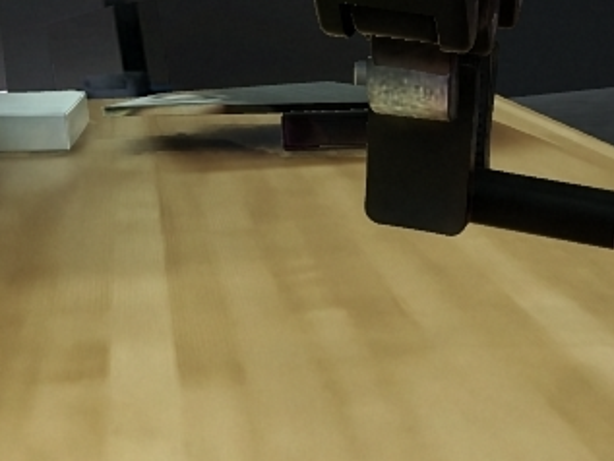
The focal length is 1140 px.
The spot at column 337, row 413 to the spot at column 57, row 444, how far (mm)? Looks like 98 mm.
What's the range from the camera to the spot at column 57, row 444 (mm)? Roughly 401 mm from the viewpoint.
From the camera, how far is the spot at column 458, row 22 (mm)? That's 186 mm.
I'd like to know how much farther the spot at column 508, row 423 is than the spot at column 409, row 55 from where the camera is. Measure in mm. Around 193 mm, I think.
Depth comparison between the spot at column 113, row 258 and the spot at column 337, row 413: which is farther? Probably the spot at column 113, row 258.
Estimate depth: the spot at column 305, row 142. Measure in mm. Around 900 mm.
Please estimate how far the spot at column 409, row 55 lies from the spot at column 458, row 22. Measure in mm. Straight line: 23 mm.
